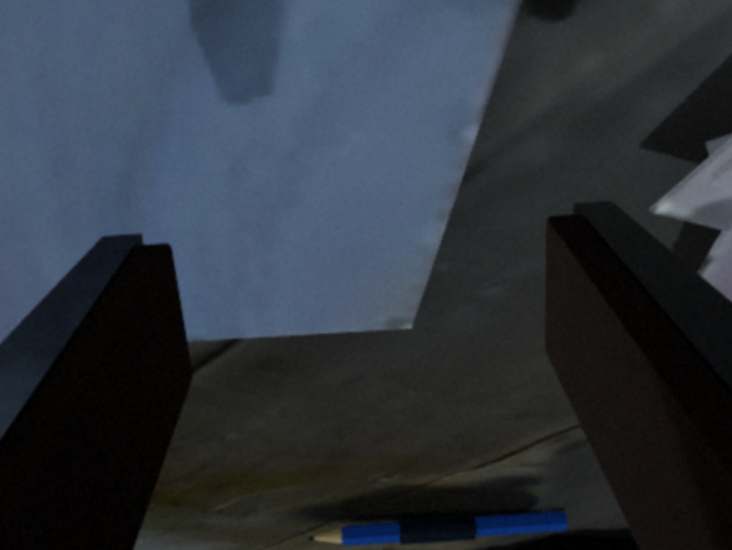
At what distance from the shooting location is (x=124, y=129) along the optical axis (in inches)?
4.93

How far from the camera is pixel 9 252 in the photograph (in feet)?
0.494

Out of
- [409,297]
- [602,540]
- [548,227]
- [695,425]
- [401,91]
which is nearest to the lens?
[695,425]

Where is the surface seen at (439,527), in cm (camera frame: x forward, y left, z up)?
(39.6, -3.5, -11.9)

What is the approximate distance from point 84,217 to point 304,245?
38mm

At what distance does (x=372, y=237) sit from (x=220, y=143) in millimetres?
38

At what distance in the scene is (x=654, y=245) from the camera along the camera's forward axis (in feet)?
0.231

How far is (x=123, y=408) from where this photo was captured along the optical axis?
63 mm

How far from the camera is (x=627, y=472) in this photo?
6.0 cm

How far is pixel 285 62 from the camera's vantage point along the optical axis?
116mm

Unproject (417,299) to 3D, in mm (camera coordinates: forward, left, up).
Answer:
(178, -11, -5)

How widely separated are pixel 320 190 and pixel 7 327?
77 mm

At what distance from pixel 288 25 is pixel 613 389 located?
0.069 metres

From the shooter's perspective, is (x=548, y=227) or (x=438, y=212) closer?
(x=548, y=227)

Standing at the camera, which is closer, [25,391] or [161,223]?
[25,391]

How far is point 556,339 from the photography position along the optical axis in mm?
81

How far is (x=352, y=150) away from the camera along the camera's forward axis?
13.3 centimetres
